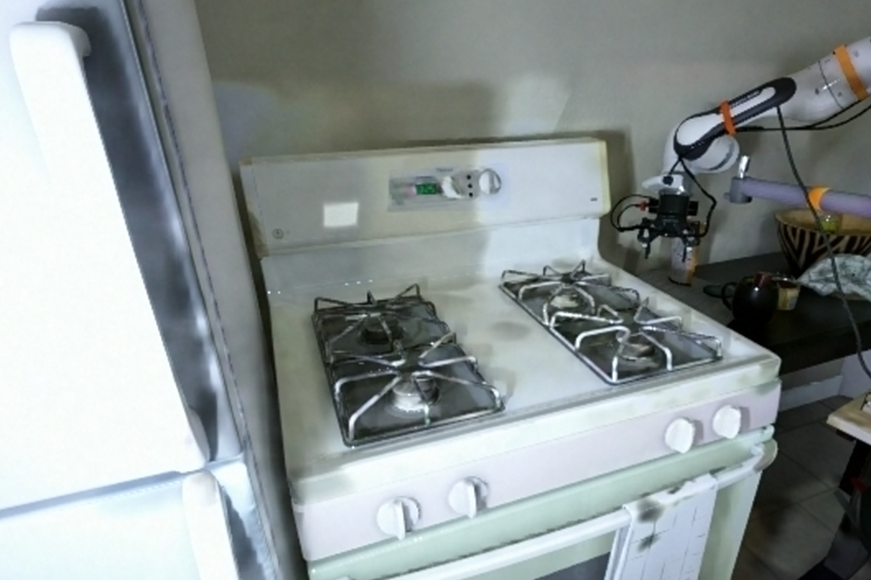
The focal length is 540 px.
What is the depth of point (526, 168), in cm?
115.0
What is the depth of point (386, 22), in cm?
113.9
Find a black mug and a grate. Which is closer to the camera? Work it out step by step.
Black mug: at (758, 308), depth ≈ 131.2 cm
Grate: at (447, 330), depth ≈ 92.8 cm
Depths: 92.8 < 131.2
Closer to the camera: grate
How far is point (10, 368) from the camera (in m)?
0.377
